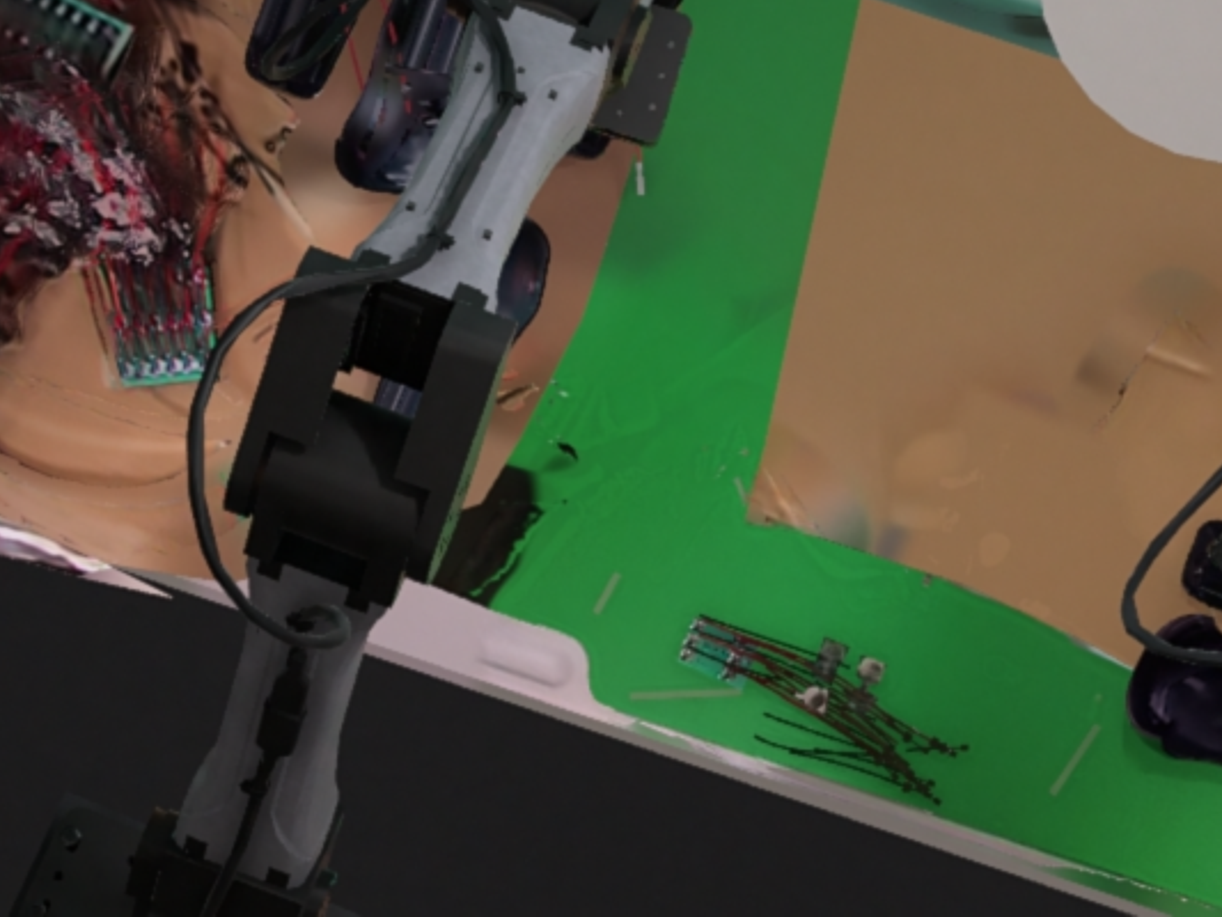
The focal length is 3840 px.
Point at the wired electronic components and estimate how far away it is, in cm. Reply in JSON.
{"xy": [150, 347], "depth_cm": 194.1}
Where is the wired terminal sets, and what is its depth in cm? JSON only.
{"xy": [721, 661], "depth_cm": 191.8}
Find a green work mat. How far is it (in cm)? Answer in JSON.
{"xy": [684, 310], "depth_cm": 198.1}
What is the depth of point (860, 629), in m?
1.938
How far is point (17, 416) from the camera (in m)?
1.931
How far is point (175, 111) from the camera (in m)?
1.979
